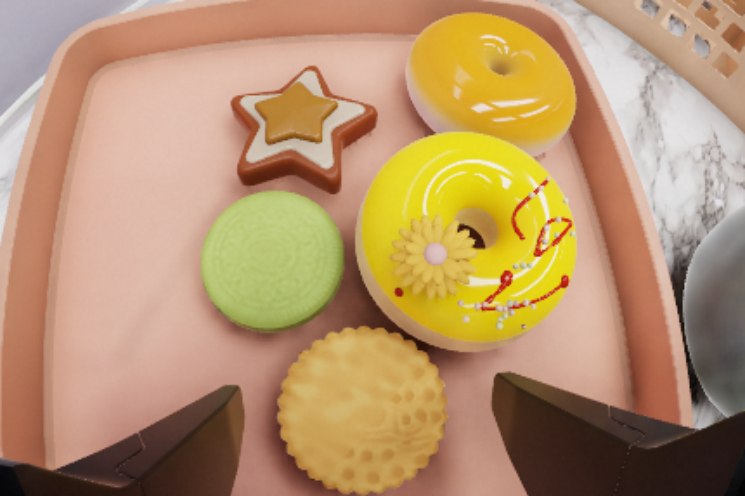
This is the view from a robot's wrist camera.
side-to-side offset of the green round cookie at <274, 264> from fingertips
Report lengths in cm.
Close to 2.7 cm left.

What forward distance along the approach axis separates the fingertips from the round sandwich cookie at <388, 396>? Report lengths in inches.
Around 0.4 in forward.

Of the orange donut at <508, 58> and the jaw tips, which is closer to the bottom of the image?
The jaw tips are nearer the bottom of the image than the orange donut at <508, 58>.

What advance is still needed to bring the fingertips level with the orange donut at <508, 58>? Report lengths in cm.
About 5.7 cm.

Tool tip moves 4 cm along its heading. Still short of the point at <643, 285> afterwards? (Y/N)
N

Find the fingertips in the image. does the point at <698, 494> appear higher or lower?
The point at <698, 494> is lower in the image.

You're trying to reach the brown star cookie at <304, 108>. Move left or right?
Left.

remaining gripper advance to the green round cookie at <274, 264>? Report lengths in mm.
34 mm in the pointing direction.

